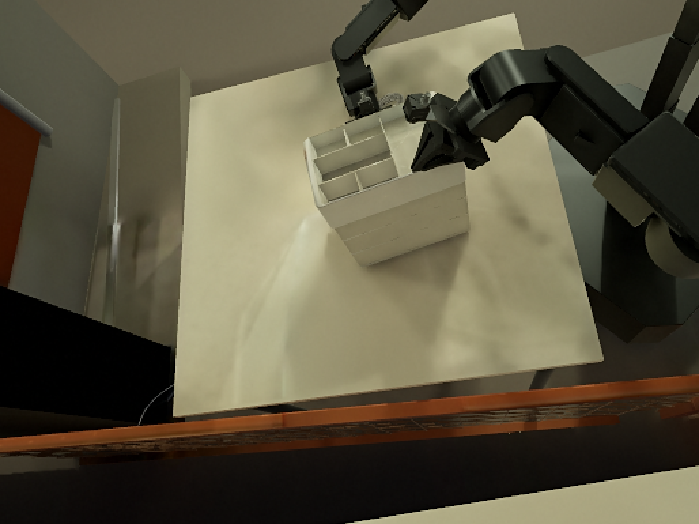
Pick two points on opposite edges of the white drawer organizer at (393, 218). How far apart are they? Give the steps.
Physical size ≈ 27.1 cm
Opposite edges: (366, 115), (412, 250)
Size in the image = √((412 − 366)² + (250 − 115)²) = 143 px
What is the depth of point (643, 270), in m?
1.361
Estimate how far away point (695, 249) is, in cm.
54.3
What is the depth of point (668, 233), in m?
0.555
